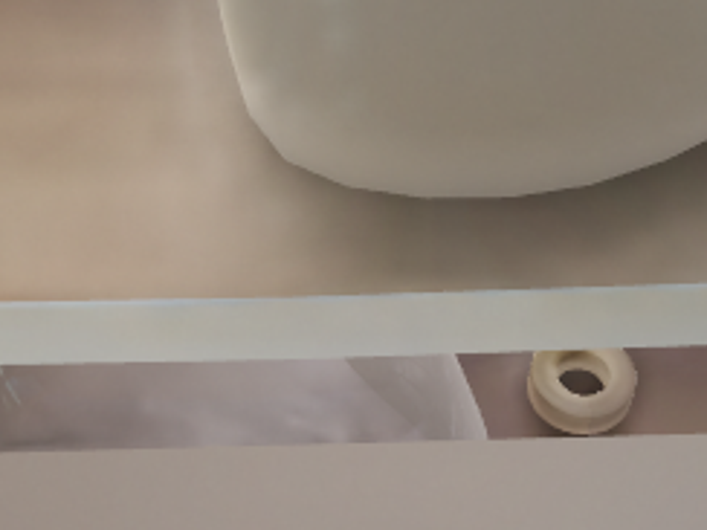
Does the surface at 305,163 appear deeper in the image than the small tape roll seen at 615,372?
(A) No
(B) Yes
A

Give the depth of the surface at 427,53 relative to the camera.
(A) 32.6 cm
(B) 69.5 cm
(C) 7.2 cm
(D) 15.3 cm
B

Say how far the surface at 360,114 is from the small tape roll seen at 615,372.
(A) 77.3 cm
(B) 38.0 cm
B

